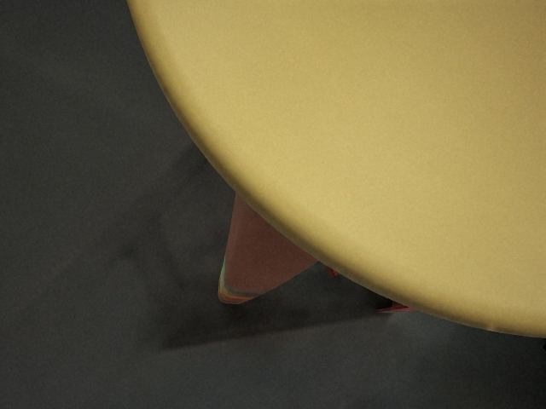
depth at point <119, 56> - 85.6cm
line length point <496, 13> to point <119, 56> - 77.6cm
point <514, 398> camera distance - 78.9cm
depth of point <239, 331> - 77.9cm
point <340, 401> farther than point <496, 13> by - 58.7cm
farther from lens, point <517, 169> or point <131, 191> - point <131, 191>
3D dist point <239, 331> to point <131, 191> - 28.1cm
